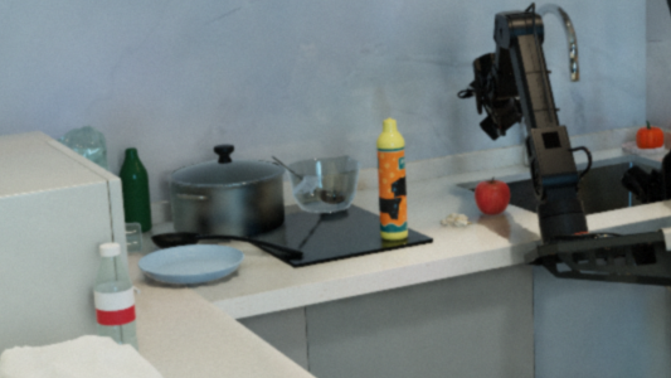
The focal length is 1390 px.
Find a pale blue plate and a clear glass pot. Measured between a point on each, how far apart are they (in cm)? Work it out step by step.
Pale blue plate: pixel (176, 266), depth: about 262.5 cm
Clear glass pot: pixel (322, 187), depth: about 290.2 cm
Offset across the image: about 32.4 cm
Depth offset = 290.2 - 262.5 = 27.7 cm
Distance = sqrt(offset across the image^2 + depth offset^2) = sqrt(32.4^2 + 27.7^2) = 42.6 cm
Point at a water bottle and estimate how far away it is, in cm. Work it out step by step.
Pixel: (121, 321)
Edge pixels: (94, 300), (134, 296)
Apparent size = sqrt((134 - 94)^2 + (300 - 296)^2) = 40 px
True size: about 5.9 cm
Depth = focal length * true size / apparent size = 1390 * 5.9 / 40 = 205.0 cm
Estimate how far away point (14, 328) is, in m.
2.065
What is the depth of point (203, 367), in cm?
210.0
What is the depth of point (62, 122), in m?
2.862
